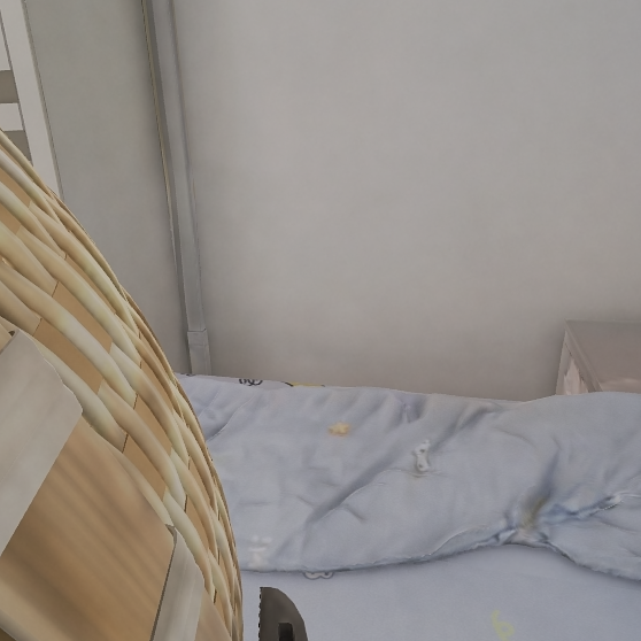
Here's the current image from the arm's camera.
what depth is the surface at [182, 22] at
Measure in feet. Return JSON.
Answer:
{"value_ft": 5.0}
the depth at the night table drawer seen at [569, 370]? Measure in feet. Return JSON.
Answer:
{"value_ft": 4.9}
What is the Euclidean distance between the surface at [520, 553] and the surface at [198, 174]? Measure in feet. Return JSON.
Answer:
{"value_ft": 4.4}
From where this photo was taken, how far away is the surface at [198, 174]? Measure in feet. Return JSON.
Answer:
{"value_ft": 5.4}
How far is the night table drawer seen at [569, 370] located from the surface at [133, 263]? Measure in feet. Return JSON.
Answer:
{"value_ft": 4.1}
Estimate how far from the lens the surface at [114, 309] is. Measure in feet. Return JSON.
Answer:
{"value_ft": 0.2}
